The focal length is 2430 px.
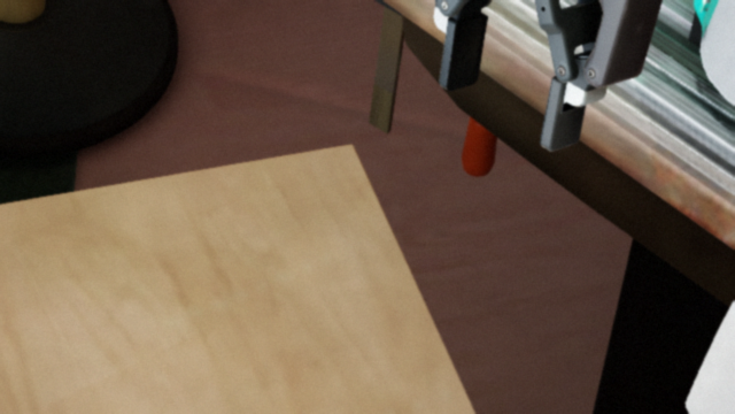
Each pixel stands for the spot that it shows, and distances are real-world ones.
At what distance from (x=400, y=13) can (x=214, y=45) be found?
962 mm

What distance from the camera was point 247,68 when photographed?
2724mm

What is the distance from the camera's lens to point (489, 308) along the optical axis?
2500mm

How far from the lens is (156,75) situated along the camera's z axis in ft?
8.750

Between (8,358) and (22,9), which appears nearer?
(8,358)

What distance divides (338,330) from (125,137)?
119.9cm

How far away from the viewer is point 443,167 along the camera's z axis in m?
2.640

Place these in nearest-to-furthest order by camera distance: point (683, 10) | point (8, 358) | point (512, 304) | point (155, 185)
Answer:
point (8, 358)
point (155, 185)
point (683, 10)
point (512, 304)

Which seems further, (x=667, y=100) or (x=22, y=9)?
(x=22, y=9)

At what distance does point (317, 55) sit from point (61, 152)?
32.9 cm

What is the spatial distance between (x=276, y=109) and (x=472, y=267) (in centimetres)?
30.5

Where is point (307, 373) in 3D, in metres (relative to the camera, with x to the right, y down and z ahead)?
(-0.036, 0.098, 1.440)

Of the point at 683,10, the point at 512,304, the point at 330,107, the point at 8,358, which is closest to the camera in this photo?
the point at 8,358

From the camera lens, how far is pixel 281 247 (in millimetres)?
1510

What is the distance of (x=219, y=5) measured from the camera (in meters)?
2.796

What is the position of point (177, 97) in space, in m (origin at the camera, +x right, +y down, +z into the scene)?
(-0.209, -0.121, 2.682)

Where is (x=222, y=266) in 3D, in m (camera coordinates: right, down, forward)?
(-0.089, 0.036, 1.495)

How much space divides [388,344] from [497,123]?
0.328 meters

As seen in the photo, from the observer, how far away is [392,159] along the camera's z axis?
8.668 feet

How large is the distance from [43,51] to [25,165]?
0.133m

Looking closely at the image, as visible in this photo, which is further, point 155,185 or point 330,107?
point 330,107

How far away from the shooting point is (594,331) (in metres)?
2.490

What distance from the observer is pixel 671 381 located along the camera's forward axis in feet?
5.722
